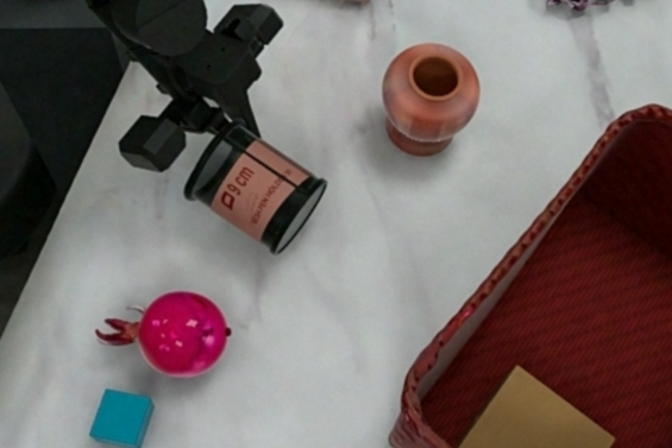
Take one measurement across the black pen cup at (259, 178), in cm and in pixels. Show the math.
Real size ≈ 8.0 cm
Edge pixels: (230, 223), (278, 151)
Apparent size = √((278 - 230)² + (223 - 151)²) = 87 px
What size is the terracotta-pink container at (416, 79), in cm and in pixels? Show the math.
Real size ≈ 11.9 cm
Edge pixels: (431, 42), (431, 155)
Apparent size = 155 - 42 = 113 px
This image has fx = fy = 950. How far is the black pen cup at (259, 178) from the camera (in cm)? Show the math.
Depth = focal length · real size / apparent size = 950 · 8.0 / 87 = 87.4 cm
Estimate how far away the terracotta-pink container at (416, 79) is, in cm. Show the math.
Depth = focal length · real size / apparent size = 950 · 11.9 / 113 = 100.0 cm
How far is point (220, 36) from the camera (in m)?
0.807
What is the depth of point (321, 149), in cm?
97.0
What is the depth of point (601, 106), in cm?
102.1
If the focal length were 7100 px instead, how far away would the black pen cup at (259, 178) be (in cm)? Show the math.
Depth = focal length · real size / apparent size = 7100 · 8.0 / 87 = 652.9 cm
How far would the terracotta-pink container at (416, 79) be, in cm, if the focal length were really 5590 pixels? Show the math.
Depth = focal length · real size / apparent size = 5590 · 11.9 / 113 = 588.7 cm
